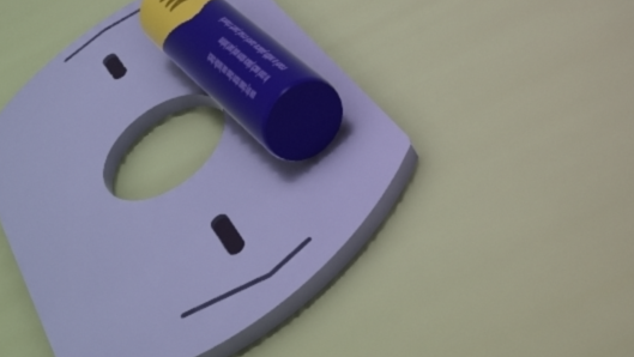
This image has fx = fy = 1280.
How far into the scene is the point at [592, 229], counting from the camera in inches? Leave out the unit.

6.5

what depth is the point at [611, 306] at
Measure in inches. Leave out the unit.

6.2

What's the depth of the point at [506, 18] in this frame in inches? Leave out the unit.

7.9

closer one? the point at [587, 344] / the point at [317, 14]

point at [587, 344]

